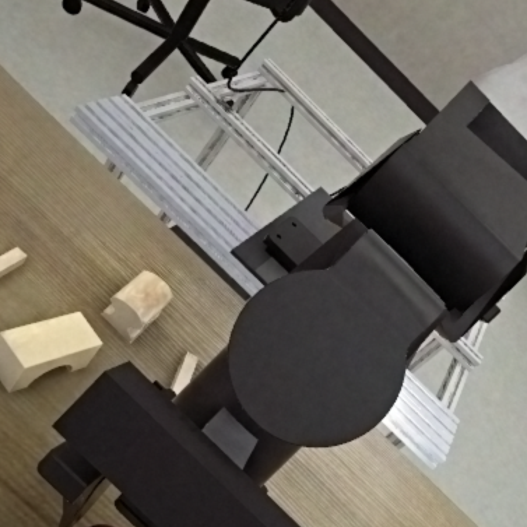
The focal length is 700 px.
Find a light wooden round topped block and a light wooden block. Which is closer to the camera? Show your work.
Light wooden round topped block: pixel (155, 295), depth ≈ 53.7 cm
Light wooden block: pixel (24, 361), depth ≈ 42.9 cm
Comparison: 42.9 < 53.7
Closer to the camera: light wooden block
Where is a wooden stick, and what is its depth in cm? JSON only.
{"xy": [2, 269], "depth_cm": 48.4}
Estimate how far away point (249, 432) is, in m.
0.290
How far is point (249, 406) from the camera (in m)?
0.223
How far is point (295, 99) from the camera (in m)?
1.030
